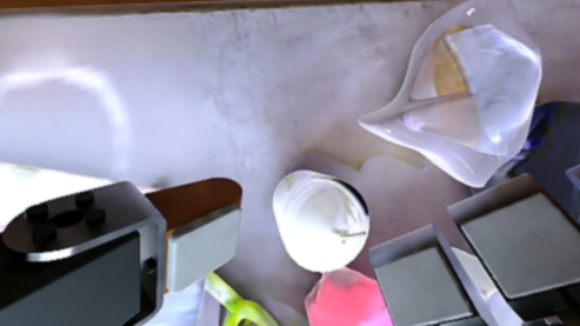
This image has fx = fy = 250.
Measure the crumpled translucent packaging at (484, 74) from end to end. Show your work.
Real size ≈ 8.9 cm
Endpoints: (424, 155), (522, 24)
Apparent size = √((522 - 424)² + (155 - 24)²) = 164 px
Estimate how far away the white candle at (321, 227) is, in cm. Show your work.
Real size ≈ 3.9 cm
Endpoints: (321, 174), (321, 271)
Apparent size = 271 - 174 = 97 px
Depth = focal length × real size / apparent size = 250 × 3.9 / 97 = 10.1 cm
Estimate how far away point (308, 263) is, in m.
0.102
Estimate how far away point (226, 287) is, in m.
0.126
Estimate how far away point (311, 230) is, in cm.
9.7
